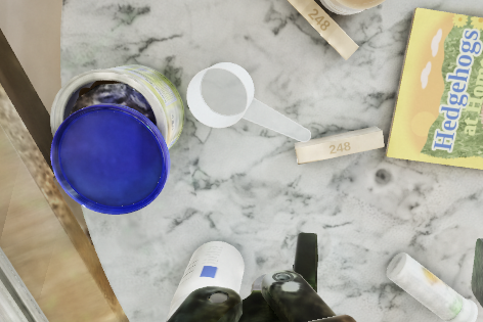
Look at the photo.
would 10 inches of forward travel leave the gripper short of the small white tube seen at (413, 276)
nope

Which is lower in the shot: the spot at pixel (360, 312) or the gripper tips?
In the shot, the spot at pixel (360, 312) appears lower than the gripper tips.

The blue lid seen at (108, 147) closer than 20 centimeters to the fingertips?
nope

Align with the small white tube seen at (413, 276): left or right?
Relative to my fingers, the small white tube seen at (413, 276) is on my right.

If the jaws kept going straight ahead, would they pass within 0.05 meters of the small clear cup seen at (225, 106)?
nope

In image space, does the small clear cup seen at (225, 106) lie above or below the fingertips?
The small clear cup seen at (225, 106) appears above the fingertips in the image.

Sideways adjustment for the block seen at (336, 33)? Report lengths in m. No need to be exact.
For the fingers to line up with the block seen at (336, 33), the hand should shift 0.01 meters to the left.

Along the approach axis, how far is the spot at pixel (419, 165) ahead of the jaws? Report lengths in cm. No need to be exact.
Measured along the approach axis, the fingertips are short of the spot at pixel (419, 165) by 24 centimeters.

